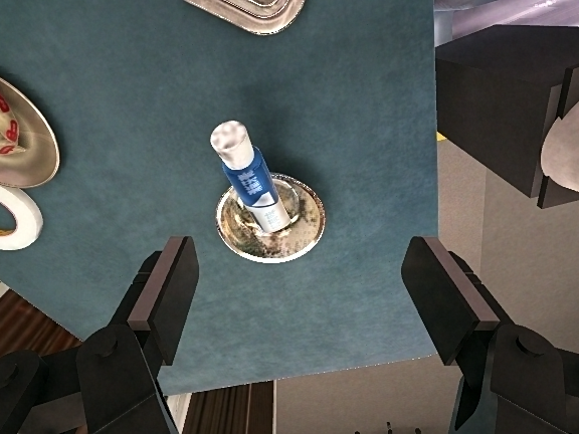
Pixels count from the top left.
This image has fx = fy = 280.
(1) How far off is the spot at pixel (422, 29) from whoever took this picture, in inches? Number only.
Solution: 10.2
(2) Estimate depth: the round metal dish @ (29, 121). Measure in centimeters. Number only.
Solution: 28.8
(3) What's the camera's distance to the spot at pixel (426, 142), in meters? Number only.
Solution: 0.320
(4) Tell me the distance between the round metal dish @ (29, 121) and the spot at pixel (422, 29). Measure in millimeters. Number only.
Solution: 408
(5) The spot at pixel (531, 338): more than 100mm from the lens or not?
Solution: No
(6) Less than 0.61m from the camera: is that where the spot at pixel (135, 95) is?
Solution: Yes
